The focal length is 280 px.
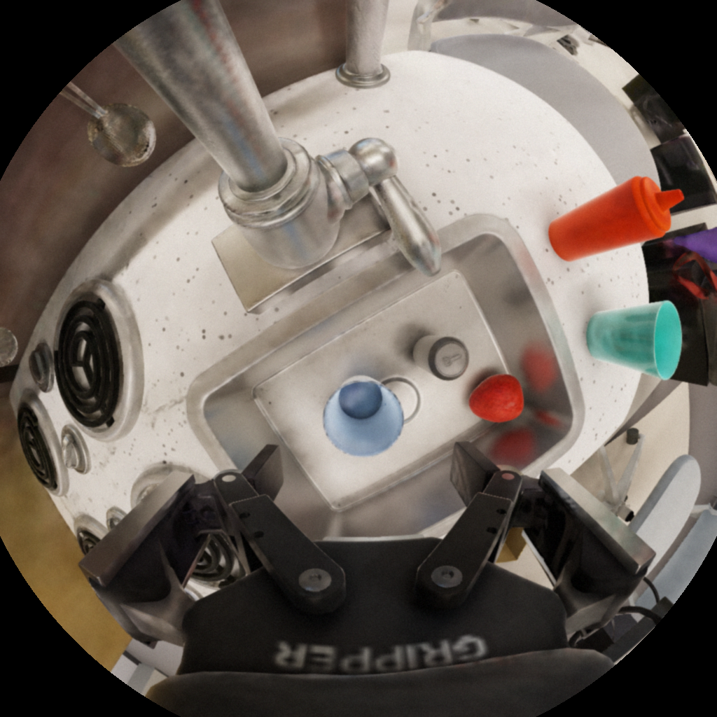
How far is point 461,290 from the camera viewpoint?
0.710 feet

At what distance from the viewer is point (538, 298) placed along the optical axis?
150 mm

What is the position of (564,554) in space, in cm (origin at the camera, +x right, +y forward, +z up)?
(6.3, 5.2, -6.0)

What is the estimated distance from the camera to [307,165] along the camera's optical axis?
7.3 cm

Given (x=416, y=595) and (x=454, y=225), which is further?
(x=454, y=225)

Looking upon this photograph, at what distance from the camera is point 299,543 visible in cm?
4.9

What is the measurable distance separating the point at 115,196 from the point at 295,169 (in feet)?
0.65

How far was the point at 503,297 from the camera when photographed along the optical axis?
0.18 metres

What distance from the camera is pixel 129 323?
0.472ft

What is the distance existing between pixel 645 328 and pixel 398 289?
16.3cm

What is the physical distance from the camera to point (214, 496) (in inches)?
3.04

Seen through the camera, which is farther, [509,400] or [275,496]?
[509,400]

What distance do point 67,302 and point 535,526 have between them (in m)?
0.34

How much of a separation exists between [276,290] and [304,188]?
6.6cm

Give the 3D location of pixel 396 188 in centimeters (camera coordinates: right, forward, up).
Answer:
(1.7, 10.6, 7.5)

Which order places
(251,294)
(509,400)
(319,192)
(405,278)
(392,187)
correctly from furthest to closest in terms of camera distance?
(509,400) → (405,278) → (251,294) → (392,187) → (319,192)

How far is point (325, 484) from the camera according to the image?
0.761 feet
